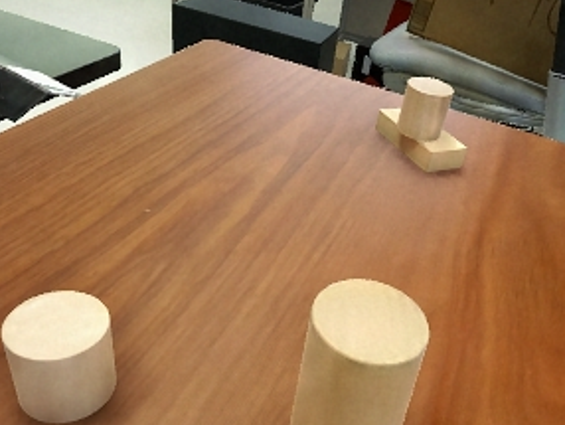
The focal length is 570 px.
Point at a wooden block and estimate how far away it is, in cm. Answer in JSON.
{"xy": [433, 151], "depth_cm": 34.1}
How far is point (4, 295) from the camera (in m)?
0.212
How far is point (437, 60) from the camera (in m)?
1.107
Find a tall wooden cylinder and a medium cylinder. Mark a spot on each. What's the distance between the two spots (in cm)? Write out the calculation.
Tall wooden cylinder: pixel (362, 352), depth ≈ 13.7 cm
Medium cylinder: pixel (415, 115), depth ≈ 34.1 cm
Offset in the image plane ≈ 11.4 cm
Depth offset = 34.1 - 13.7 = 20.4 cm
Straight-line distance = √(offset in the image plane² + depth offset²) = √(11.4² + 20.4²) = 23.4 cm
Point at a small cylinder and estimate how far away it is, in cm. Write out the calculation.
Location: (54, 382)
Edges: (47, 292), (78, 418)
Size in pixels = √((78 - 47)² + (418 - 292)²) = 130 px
Physical size ≈ 4.0 cm
Depth = focal length × physical size / size in pixels = 570 × 4.0 / 130 = 17.5 cm
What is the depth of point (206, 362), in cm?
20.3
